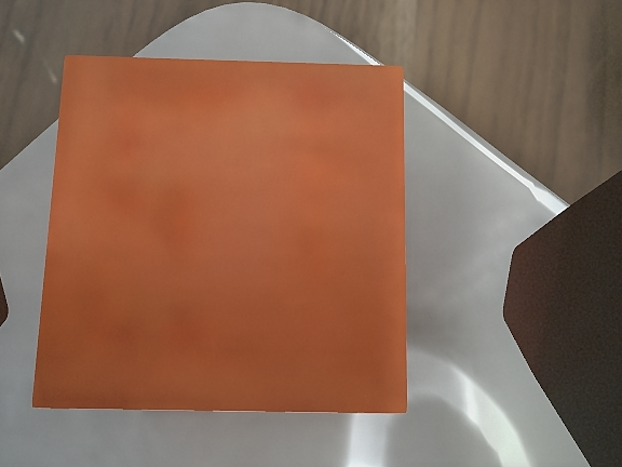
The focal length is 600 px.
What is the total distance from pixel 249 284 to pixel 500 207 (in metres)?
0.081

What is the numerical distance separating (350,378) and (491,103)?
11.3 centimetres

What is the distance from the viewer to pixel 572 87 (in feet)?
0.573

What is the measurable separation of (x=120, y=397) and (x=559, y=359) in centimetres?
5.9

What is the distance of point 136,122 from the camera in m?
0.092

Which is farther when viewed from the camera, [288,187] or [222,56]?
[222,56]

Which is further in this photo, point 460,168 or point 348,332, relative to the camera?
point 460,168

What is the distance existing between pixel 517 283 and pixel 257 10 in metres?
0.100

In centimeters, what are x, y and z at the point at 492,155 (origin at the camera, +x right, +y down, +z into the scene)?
(4.5, -1.9, 14.8)

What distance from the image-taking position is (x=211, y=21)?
149 mm

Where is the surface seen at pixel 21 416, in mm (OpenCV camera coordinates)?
(-66, 42, 136)

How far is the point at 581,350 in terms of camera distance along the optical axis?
2.60 inches

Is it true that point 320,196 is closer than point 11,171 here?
Yes

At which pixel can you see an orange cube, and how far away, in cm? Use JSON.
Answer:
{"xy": [179, 203], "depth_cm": 9.0}

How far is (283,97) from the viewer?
0.094 m

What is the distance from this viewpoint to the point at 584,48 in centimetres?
17.9

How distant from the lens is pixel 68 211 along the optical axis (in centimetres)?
8.9

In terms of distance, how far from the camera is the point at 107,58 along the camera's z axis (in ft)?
0.307
